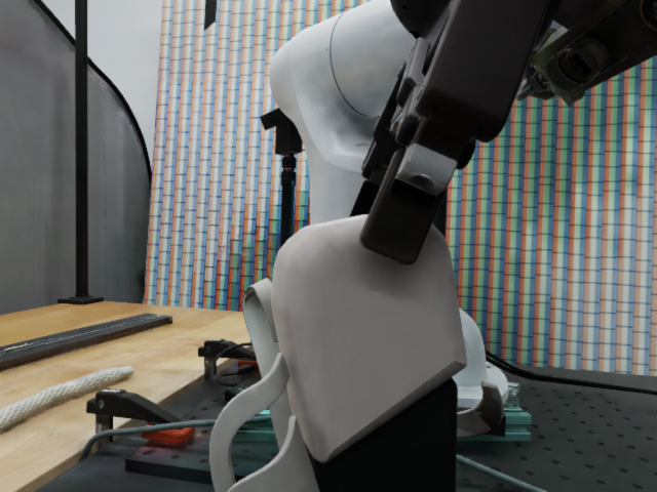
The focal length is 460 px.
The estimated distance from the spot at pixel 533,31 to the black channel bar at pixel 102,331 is 0.848 m.
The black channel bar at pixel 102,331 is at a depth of 0.819 m.
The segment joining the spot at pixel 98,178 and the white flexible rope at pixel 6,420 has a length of 1.107 m.
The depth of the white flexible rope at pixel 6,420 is 0.457 m.
